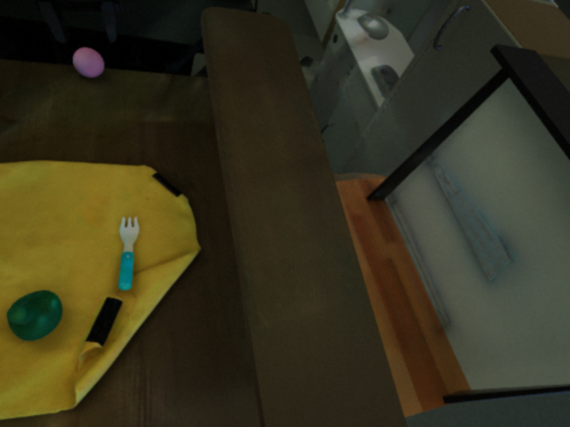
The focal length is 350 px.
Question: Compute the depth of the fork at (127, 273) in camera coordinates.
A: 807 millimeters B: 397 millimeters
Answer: B

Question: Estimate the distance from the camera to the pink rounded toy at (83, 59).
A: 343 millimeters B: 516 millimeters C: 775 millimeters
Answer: B

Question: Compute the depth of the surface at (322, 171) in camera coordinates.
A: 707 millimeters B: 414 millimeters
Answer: B

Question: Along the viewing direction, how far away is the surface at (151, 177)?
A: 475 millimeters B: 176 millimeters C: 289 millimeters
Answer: A

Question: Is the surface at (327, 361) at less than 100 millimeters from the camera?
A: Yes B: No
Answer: B

